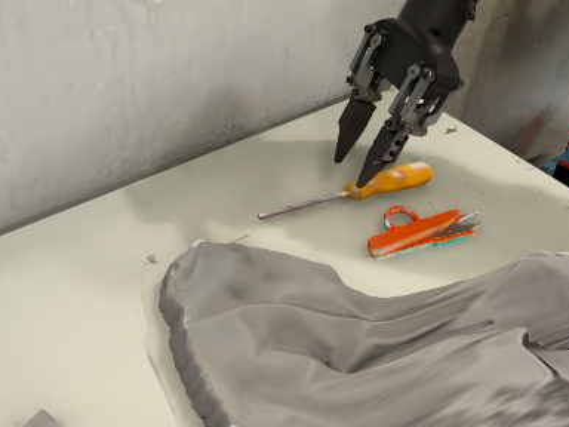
**Question:** Find the distance between the spot at <348, 417> and the camera. Measure in millimeters. Digits only.
**Answer:** 422

**Question:** Which of these two is further from the camera: the orange thread snips at <431, 233>, the spot at <421, 146>?
**Answer:** spot at <421, 146>

**Question:** So how far away from us is the yellow screwdriver at <394, 183> in this picture (millimeters)? Digits only.
**Answer:** 658

**Question:** I'd like to know the distance between the yellow screwdriver at <394, 183> and the orange thread snips at <431, 233>. Measure in millimeters. Digits only.
**Answer:** 62

**Question:** Give me the depth of the spot at <320, 283>. Measure in millimeters. Digits only.
**Answer:** 544

**Question:** Find how much deeper the spot at <294, 95> is than the spot at <340, 356> in this image. Measure in millimeters. Digits only.
**Answer:** 255

